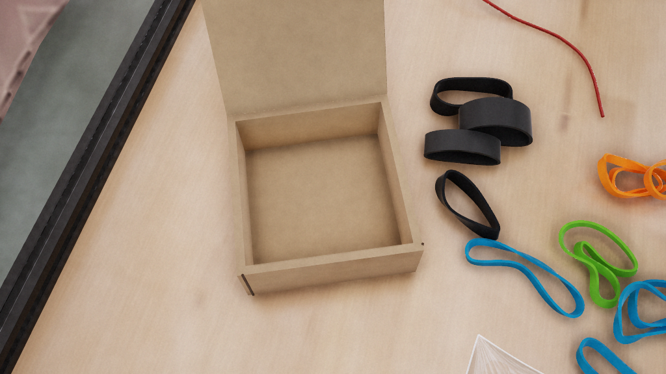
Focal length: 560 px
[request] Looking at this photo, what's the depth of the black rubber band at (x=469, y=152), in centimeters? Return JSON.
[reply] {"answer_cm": 38.2}
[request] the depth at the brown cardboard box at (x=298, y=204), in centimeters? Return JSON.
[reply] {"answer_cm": 36.6}
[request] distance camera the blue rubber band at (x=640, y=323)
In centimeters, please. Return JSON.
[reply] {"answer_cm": 32.6}
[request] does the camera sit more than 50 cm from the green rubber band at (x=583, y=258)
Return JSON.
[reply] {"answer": false}
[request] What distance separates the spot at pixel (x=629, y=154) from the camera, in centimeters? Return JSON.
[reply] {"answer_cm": 38.3}
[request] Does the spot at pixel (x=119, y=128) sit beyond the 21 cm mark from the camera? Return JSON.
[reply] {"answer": true}
